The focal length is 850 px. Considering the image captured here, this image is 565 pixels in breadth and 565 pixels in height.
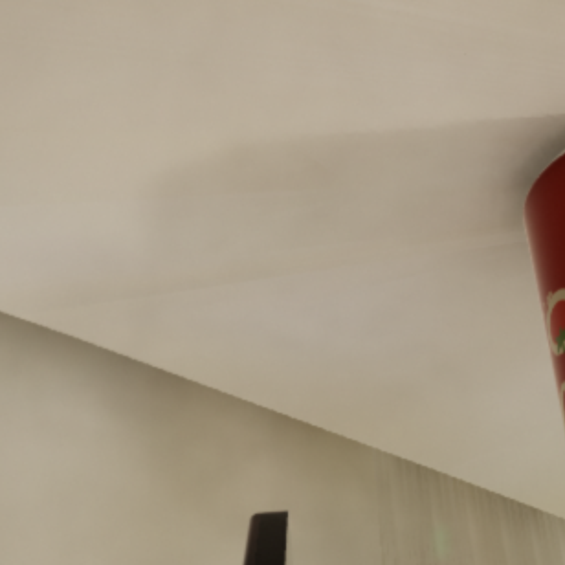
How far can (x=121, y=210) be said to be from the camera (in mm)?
316

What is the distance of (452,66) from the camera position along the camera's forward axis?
0.877ft

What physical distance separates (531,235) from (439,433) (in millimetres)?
205

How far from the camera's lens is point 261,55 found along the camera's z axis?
0.263 m

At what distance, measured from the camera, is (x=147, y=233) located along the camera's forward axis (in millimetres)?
327

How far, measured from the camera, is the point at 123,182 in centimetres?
30.5

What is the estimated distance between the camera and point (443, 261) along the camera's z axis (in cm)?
34.4

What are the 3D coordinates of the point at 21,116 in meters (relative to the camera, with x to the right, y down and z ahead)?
(-0.080, -0.050, 0.281)

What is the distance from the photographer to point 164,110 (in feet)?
0.918

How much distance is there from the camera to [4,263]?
0.339 meters

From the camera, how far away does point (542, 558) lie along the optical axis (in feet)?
1.843

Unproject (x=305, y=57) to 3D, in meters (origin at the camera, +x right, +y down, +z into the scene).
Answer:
(0.007, -0.064, 0.264)

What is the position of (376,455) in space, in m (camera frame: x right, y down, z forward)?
(0.056, 0.103, 0.498)
